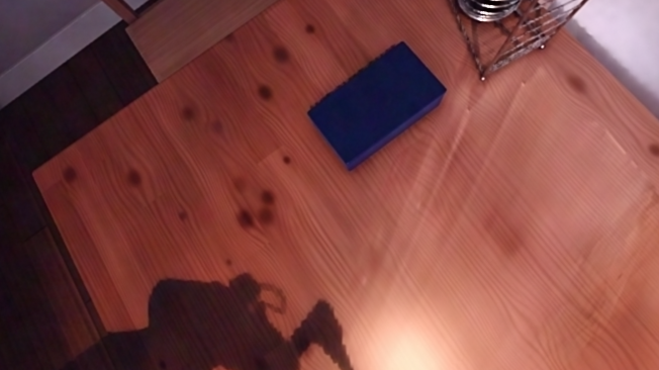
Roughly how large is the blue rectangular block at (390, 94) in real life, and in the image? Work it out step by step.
True size ≈ 15.4 cm
Endpoints: (326, 143), (427, 67)
Size in pixels = √((427 - 326)² + (143 - 67)²) = 126 px
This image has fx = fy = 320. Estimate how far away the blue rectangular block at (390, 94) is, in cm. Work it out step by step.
Depth = focal length × true size / size in pixels = 320 × 15.4 / 126 = 39.1 cm
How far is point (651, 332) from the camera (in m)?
0.355
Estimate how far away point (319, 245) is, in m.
0.419
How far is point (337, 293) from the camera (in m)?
0.407
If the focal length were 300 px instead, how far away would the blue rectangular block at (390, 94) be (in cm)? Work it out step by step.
Depth = focal length × true size / size in pixels = 300 × 15.4 / 126 = 36.7 cm
